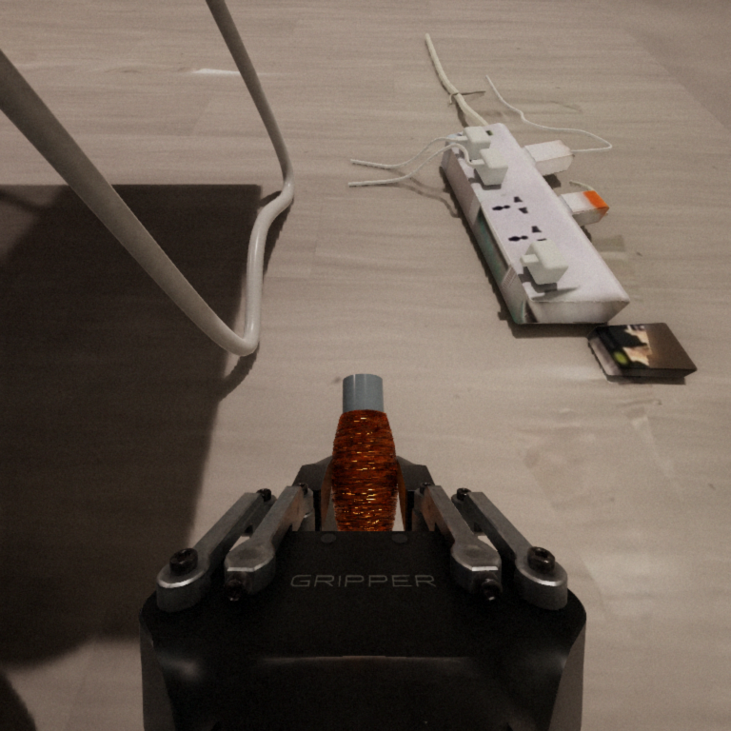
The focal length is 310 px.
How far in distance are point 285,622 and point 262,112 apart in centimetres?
46.3

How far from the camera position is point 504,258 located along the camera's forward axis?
1.097ft

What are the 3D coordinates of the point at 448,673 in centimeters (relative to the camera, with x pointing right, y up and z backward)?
(1.2, -4.3, -4.3)

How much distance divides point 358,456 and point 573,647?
10.8cm

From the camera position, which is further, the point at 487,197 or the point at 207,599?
the point at 487,197

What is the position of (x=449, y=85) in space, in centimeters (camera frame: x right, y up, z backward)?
(15.7, 52.3, -58.0)

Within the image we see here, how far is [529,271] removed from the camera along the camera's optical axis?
313 millimetres

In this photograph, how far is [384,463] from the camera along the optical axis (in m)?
0.159

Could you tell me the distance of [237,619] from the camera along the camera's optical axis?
0.062 m

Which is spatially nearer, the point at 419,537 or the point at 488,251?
the point at 419,537

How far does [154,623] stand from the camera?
0.199 ft

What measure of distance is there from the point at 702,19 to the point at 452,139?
1.027m

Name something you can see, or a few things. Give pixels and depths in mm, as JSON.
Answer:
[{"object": "black box", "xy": [657, 343], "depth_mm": 298}, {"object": "white adapter plug", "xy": [550, 155], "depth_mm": 416}, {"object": "copper-wrapped grey tube", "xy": [361, 479], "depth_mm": 153}]

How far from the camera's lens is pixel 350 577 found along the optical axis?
0.240ft

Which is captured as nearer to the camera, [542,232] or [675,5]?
[542,232]

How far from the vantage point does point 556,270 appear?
28.7cm

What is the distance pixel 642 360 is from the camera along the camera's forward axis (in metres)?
0.289

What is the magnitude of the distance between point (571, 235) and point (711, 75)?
28.00 inches
